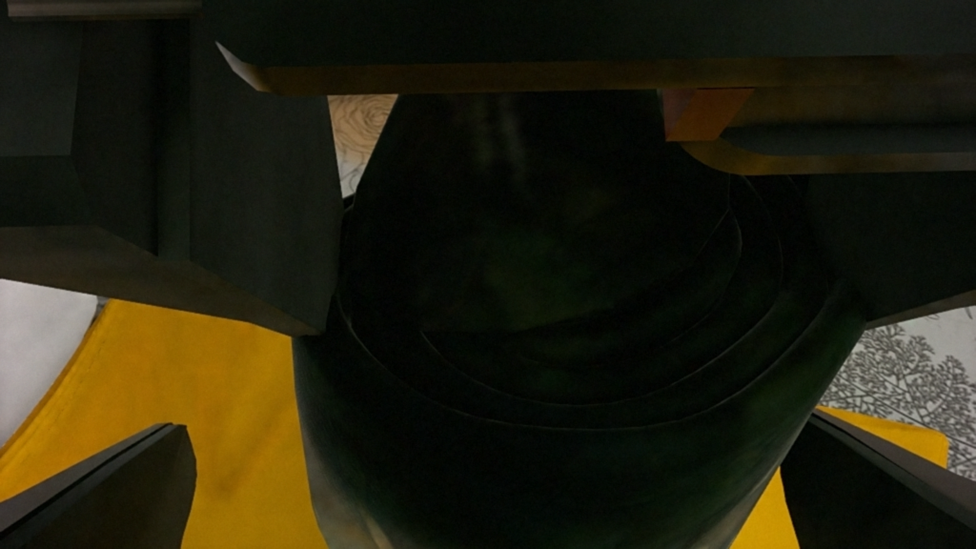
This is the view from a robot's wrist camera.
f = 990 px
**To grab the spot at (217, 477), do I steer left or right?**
Left.

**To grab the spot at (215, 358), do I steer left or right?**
Left.

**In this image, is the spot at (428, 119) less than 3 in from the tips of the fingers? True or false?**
True.

